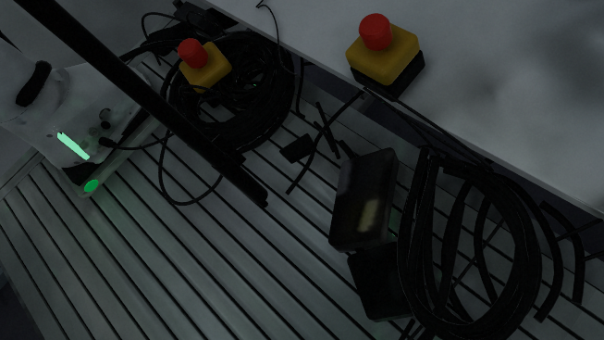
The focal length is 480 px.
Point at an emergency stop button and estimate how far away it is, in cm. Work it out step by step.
Position in the image: (203, 58)
Edges: (182, 59), (233, 69)
Span in the image = √((233 − 182)² + (69 − 59)²) = 52 px
True span ≈ 8.3 cm
Depth = focal length × true span / span in the image = 480 × 8.3 / 52 = 76.6 cm
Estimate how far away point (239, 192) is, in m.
0.742
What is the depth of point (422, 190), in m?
0.626
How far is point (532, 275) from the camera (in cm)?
52.4
